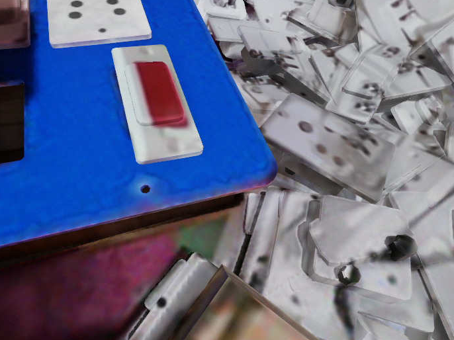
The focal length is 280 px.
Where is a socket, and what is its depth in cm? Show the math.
Pixel: (311, 146)
Endpoints: (266, 121), (385, 180)
Apparent size = sqrt((385 - 266)^2 + (180 - 121)^2) = 133 px
Real size: about 5.6 cm
Depth = focal length * real size / apparent size = 280 * 5.6 / 133 = 11.8 cm
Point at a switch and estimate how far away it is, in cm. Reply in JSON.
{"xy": [2, 12], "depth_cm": 11.8}
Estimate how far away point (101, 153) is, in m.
0.092
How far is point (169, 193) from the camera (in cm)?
8.8
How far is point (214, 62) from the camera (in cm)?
12.5
